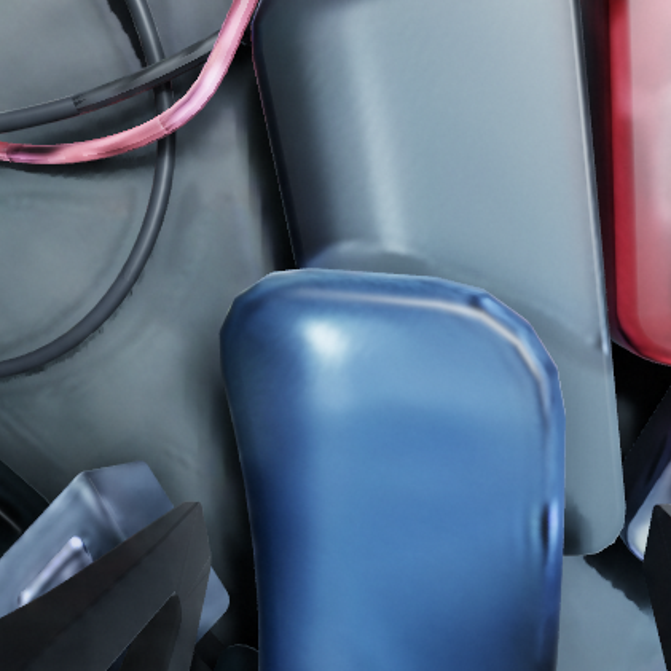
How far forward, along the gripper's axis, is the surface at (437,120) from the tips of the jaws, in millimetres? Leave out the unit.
38
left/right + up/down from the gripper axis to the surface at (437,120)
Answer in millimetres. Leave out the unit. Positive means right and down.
[2, -61]
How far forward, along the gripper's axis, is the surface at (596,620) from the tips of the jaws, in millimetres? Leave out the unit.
24
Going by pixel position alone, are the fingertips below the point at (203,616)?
no
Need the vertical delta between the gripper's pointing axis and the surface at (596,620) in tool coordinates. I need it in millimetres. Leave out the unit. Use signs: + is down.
48
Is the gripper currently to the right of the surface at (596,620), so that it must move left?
no
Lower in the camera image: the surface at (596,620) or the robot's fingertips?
the surface at (596,620)
